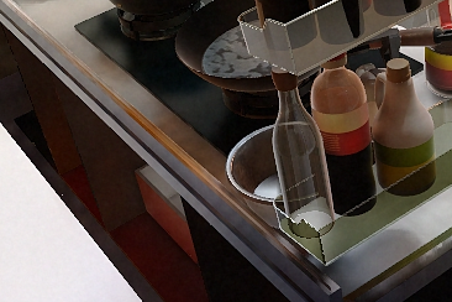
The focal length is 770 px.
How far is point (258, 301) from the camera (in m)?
1.723
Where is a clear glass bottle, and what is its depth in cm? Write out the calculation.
Pixel: (300, 165)
Edges: (276, 164), (324, 155)
Apparent size = √((324 - 276)² + (164 - 155)²) = 49 px
Real size ≈ 6.4 cm
Depth = focal length × real size / apparent size = 770 × 6.4 / 49 = 100.6 cm
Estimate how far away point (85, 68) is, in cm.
165.6
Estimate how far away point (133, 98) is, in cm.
161.5
